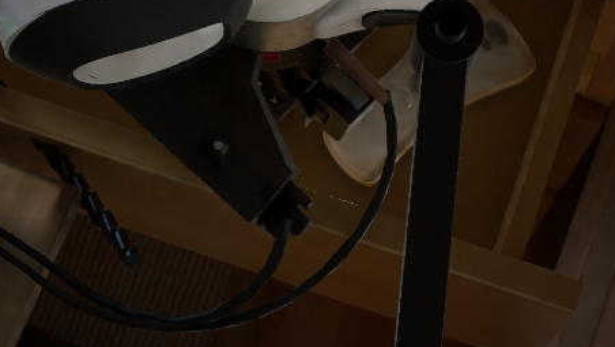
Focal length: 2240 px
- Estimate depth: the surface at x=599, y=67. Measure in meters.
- Around 1.34 metres.
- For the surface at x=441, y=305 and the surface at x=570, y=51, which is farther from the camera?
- The more distant is the surface at x=570, y=51.
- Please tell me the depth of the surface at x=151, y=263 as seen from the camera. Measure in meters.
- 1.87 metres, roughly.
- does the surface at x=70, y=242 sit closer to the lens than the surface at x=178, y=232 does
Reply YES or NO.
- NO.
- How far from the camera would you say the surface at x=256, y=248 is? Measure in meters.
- Looks like 1.27 metres.
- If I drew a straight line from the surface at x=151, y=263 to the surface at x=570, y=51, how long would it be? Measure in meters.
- About 0.69 metres, straight-line.
